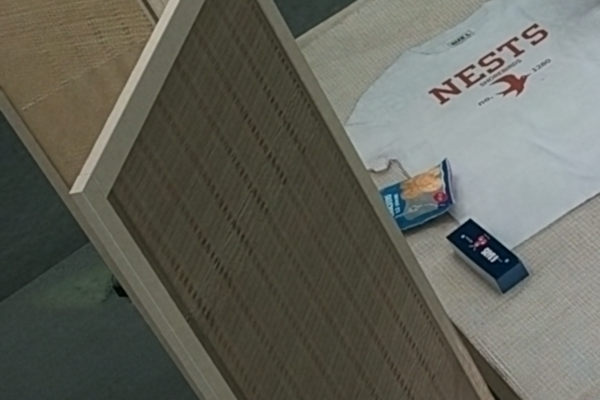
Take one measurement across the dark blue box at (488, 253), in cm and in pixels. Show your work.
True span ≈ 6.0 cm
Edge pixels: (475, 270), (499, 241)
Apparent span = √((499 - 475)² + (270 - 241)²) = 38 px
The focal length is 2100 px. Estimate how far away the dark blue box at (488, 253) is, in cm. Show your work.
Depth = focal length × true span / apparent span = 2100 × 6.0 / 38 = 331.6 cm
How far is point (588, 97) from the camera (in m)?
3.547
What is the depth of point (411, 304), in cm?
266.1
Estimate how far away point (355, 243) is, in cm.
254.8
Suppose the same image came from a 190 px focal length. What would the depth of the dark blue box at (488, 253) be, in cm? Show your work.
Depth = focal length × true span / apparent span = 190 × 6.0 / 38 = 30.0 cm
